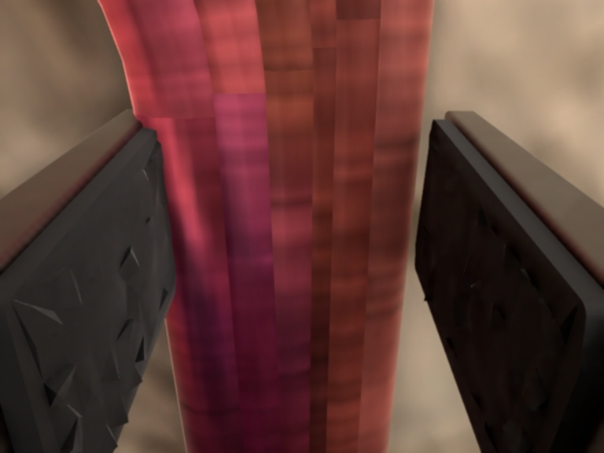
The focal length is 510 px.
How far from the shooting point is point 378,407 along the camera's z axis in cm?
9.0

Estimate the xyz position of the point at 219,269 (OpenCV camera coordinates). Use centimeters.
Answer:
(-1.2, 0.6, 7.3)

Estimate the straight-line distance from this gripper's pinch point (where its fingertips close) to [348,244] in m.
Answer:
0.010

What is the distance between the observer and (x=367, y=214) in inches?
2.90

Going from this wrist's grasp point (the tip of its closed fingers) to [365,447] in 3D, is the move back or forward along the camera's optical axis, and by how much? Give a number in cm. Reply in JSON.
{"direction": "forward", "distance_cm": 1.8}

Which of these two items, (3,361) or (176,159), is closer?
(3,361)

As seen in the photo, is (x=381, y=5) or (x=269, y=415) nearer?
(x=381, y=5)

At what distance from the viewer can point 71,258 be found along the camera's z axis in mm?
40

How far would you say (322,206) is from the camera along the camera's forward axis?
0.072 metres

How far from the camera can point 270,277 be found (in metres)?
0.075

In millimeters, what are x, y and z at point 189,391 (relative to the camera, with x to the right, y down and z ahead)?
(-18, 26, 82)

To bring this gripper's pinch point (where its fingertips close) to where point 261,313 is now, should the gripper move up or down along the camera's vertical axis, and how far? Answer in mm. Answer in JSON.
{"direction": "down", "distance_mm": 17}

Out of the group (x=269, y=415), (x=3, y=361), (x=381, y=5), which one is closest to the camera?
(x=3, y=361)

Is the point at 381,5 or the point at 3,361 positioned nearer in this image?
the point at 3,361

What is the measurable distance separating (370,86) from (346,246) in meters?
0.023

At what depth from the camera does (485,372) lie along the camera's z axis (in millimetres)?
48

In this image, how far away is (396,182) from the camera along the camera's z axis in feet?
0.238

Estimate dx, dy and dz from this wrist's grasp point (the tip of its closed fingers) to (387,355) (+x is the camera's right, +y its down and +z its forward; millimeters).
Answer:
(15, 26, 10)

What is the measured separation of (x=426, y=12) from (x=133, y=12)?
0.036 m

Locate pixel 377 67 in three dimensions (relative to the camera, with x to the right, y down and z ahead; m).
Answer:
(0.010, -0.020, 0.065)

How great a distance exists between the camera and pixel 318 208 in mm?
72

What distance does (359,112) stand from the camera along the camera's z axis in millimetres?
67

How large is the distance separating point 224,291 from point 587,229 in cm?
4.9

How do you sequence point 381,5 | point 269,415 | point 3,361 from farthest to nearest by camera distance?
point 269,415 > point 381,5 > point 3,361

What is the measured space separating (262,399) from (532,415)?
0.171ft

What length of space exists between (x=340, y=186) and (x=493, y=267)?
29 mm
